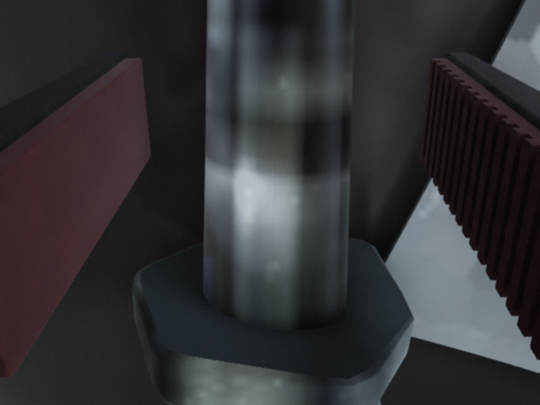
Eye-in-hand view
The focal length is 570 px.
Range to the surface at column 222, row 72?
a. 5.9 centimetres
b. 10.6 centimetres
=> b
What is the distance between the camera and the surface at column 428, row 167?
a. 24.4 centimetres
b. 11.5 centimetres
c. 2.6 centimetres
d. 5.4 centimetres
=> b
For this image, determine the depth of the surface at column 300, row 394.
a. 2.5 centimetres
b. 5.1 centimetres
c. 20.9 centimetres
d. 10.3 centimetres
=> d
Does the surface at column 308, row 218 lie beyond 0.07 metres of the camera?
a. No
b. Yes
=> b
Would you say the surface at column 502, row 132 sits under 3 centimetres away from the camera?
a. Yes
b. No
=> b
